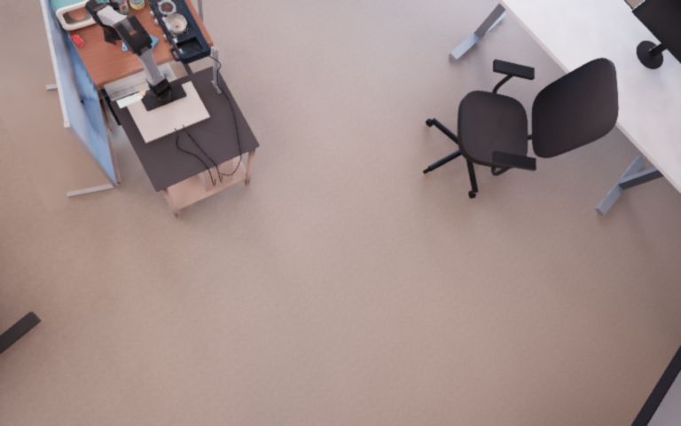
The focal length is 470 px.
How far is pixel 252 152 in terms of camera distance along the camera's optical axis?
2.39 metres

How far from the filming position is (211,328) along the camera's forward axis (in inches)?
108.17

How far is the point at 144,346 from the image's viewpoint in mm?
2647

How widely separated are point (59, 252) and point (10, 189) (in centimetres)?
45.7

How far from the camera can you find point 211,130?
2279 mm

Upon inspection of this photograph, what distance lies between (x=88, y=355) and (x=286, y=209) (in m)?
1.38

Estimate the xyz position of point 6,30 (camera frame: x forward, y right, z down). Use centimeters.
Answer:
(285.8, -202.1, -110.3)

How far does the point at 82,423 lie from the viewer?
2.50m

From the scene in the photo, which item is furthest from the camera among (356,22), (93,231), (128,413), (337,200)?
(356,22)

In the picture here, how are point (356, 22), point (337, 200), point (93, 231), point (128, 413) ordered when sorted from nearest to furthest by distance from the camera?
point (128, 413) → point (93, 231) → point (337, 200) → point (356, 22)

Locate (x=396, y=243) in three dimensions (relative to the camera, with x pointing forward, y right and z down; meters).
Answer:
(3.130, 0.373, 0.203)

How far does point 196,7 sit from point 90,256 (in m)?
1.76

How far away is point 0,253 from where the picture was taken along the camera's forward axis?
258.6cm

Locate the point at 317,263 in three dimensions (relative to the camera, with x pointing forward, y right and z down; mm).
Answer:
(2977, -148, 316)

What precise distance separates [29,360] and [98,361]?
33.9 centimetres

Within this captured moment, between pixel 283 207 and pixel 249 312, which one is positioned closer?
pixel 249 312

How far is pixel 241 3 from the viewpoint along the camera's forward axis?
3261mm

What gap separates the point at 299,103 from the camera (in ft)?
10.48

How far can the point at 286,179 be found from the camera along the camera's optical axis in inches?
120.24

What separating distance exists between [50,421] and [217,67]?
2015mm

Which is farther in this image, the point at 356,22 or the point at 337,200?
the point at 356,22

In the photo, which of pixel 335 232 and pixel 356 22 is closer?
pixel 335 232

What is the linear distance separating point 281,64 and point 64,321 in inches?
81.03
